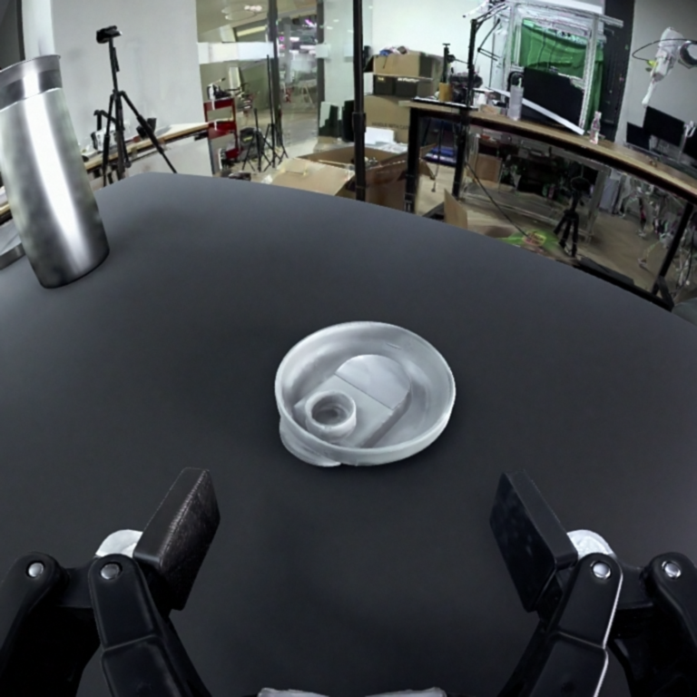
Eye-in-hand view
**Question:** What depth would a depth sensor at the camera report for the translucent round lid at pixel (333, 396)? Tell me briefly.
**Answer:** Along the camera's viewing axis, the translucent round lid at pixel (333, 396) is 16.5 centimetres out.

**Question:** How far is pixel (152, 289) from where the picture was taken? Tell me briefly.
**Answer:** The range from the camera to pixel (152, 289) is 27.0 centimetres.

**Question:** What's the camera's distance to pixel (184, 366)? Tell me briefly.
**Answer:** In this image, the depth of pixel (184, 366) is roughly 20.4 centimetres.

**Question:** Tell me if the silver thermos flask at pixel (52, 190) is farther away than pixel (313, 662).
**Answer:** Yes.

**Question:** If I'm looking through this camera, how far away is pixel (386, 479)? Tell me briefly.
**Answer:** The camera sees pixel (386, 479) at a depth of 15.3 centimetres.

